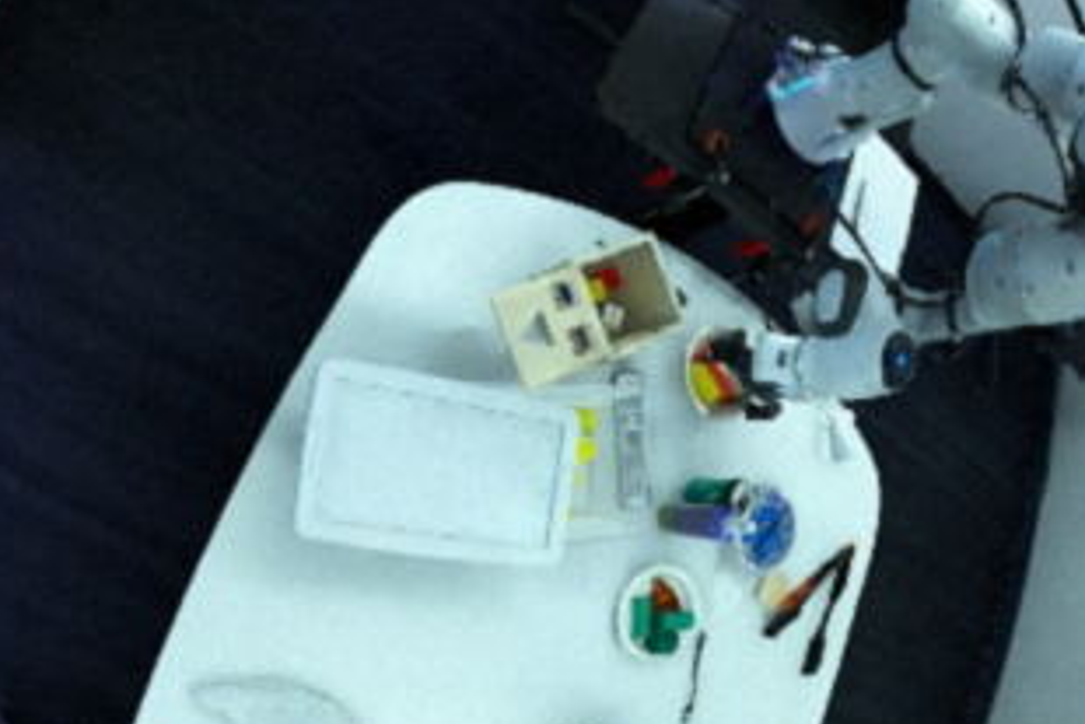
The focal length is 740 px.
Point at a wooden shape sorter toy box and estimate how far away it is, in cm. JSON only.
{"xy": [645, 316], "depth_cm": 104.5}
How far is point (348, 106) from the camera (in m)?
1.599
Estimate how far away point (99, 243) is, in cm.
127.5
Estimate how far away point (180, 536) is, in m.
1.356
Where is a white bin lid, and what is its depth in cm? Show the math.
Position in the image: (390, 480)
Endpoints: (422, 555), (451, 380)
Span in the image = sqrt((451 - 422)^2 + (555 - 380)^2) = 177 px
Actual span ≈ 20.1 cm
Depth = focal length * actual span / span in the image = 740 * 20.1 / 177 = 84.0 cm
